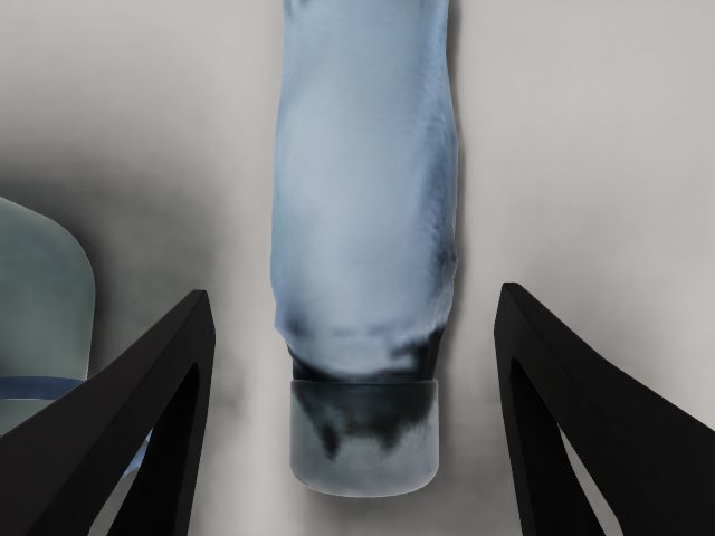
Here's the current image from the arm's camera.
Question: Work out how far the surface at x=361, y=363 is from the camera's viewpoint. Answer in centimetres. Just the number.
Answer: 17.9

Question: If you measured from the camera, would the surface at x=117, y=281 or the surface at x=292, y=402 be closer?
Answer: surface at x=292, y=402

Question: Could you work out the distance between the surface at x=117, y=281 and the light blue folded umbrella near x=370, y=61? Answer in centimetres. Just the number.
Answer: 12.2

